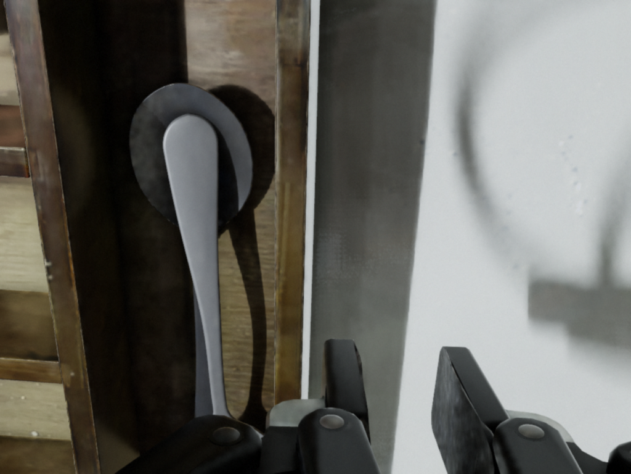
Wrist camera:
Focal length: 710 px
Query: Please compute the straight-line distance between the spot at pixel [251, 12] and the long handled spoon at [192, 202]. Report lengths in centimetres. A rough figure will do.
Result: 6
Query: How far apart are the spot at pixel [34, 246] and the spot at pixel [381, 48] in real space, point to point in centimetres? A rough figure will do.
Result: 14
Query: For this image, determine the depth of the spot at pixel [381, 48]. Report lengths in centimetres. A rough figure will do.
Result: 23
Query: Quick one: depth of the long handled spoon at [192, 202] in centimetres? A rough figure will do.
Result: 23
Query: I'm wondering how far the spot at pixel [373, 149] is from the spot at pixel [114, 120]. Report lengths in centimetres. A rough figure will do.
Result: 9
